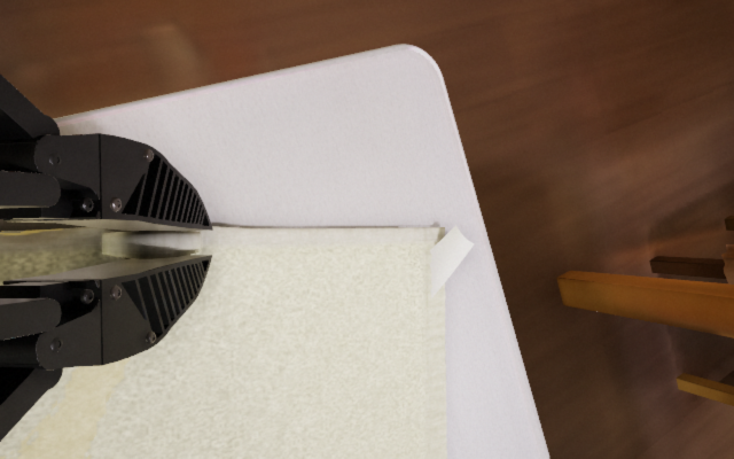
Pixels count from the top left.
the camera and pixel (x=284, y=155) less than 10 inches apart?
yes
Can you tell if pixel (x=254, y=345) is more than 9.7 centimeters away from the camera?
yes
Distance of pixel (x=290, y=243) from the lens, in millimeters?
roughly 211 millimeters
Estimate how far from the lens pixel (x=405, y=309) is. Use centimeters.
roughly 23.7 centimeters
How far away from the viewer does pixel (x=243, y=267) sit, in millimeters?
roughly 201 millimeters
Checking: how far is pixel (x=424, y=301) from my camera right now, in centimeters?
roughly 24.3 centimeters
